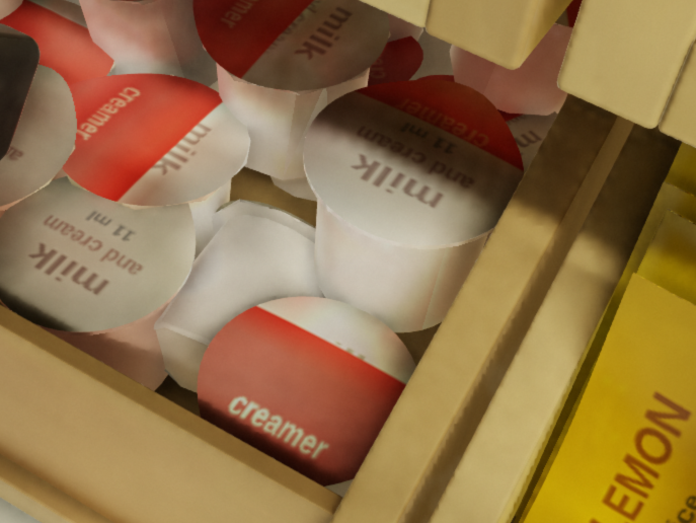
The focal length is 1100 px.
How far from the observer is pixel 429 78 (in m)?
0.223

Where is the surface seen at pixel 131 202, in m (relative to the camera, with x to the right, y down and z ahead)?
(-0.037, -0.010, 0.190)

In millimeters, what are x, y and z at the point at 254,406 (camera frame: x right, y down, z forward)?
(-14, 22, 168)

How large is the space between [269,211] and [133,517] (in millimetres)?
55

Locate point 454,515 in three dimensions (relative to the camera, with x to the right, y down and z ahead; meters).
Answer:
(0.013, 0.032, 0.140)

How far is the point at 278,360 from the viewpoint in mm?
173

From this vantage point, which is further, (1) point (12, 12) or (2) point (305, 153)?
(1) point (12, 12)

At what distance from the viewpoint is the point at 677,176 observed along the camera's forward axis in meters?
0.137

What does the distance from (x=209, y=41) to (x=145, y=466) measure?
0.076 meters

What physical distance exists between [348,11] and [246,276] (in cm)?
5.3

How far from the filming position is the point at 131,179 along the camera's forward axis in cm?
19.3

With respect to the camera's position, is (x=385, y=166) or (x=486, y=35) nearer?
(x=486, y=35)

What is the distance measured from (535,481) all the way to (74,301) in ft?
0.257

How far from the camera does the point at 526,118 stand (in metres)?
0.217

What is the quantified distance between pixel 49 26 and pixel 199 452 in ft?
0.348

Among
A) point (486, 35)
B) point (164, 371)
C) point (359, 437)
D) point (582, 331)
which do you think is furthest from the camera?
point (164, 371)

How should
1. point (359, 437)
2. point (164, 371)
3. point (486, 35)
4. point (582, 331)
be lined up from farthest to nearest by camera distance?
point (164, 371) → point (359, 437) → point (582, 331) → point (486, 35)

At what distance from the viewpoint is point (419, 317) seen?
18.2cm

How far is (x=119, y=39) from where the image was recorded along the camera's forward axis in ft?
0.686

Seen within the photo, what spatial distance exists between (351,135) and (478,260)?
0.035 metres

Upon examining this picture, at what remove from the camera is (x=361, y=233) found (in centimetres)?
16.2

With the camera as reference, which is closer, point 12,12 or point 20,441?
point 20,441

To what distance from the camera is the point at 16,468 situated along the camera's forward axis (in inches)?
7.47
